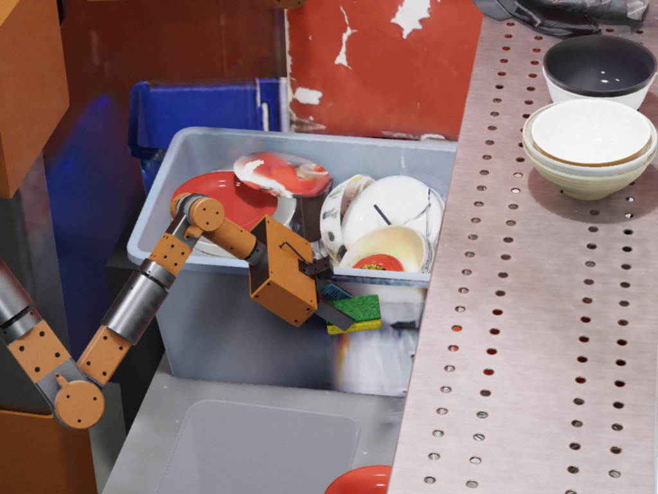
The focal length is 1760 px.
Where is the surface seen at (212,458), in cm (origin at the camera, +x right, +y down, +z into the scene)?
(-20.9, 37.9, 315.2)

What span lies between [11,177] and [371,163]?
0.847m

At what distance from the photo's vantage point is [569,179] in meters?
2.171

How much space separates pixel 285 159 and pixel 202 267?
382 millimetres

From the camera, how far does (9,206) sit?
2.684 metres

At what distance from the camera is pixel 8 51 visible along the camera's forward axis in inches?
98.95

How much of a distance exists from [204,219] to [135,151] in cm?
102.8

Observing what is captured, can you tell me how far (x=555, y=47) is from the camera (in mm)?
2395

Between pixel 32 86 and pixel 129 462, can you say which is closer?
pixel 32 86

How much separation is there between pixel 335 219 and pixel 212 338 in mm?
304

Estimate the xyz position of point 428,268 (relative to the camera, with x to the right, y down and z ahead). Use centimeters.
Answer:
(16.9, 3.6, 297.9)

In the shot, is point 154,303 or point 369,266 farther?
point 369,266

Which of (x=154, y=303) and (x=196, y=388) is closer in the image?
(x=154, y=303)

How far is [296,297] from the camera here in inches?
97.06

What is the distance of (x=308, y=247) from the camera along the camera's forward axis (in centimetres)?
259.0

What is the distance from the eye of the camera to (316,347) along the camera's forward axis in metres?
3.028

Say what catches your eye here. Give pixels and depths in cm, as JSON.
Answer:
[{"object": "bowl", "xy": [611, 64], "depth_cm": 241.9}, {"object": "shiny plate", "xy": [268, 168], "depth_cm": 320.5}]

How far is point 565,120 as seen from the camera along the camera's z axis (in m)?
2.274
